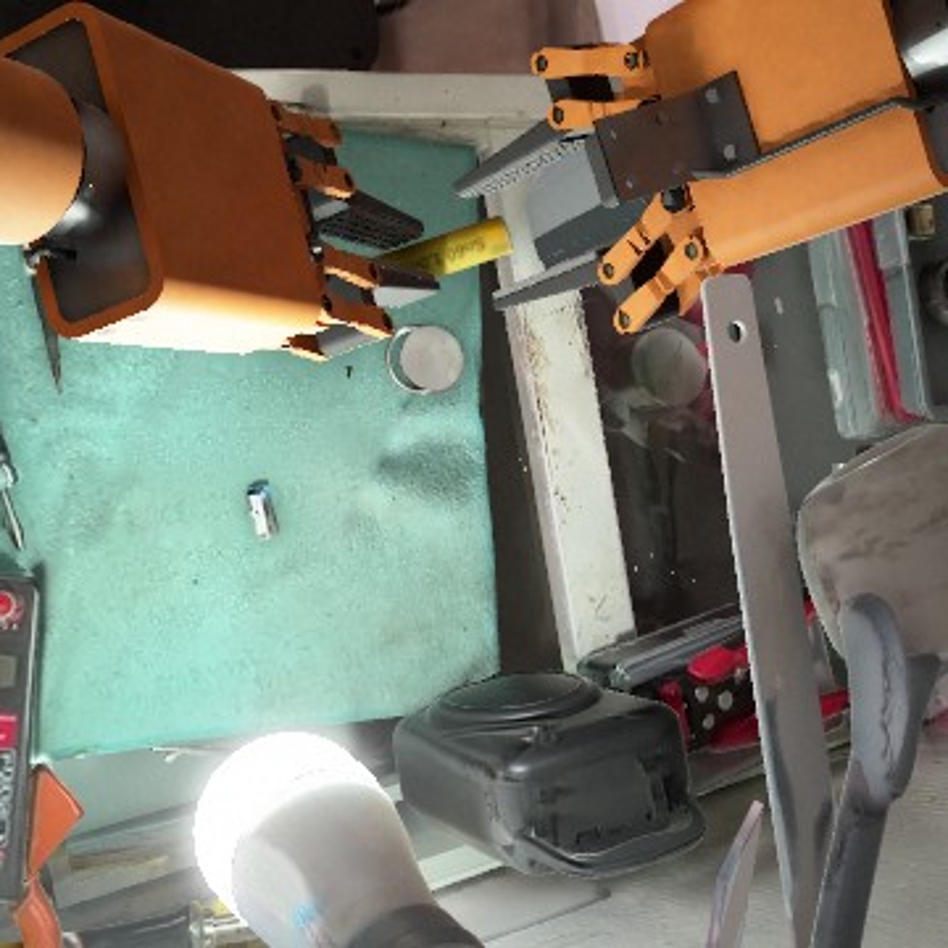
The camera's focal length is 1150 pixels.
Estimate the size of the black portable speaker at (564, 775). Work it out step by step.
True size: about 15.3 cm
Opposite edges: (398, 775), (689, 775)
Apparent size = 689 - 398 = 291 px
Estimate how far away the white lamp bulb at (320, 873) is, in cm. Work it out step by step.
True size: about 5.0 cm
Opposite edges: (245, 922), (402, 822)
Apparent size = sqrt((402 - 245)^2 + (922 - 822)^2) = 186 px
Distance from the camera = focal length * true size / apparent size = 1150 * 5.0 / 186 = 30.9 cm
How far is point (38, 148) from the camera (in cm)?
26.3
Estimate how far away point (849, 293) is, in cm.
75.4
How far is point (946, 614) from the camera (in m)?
0.240
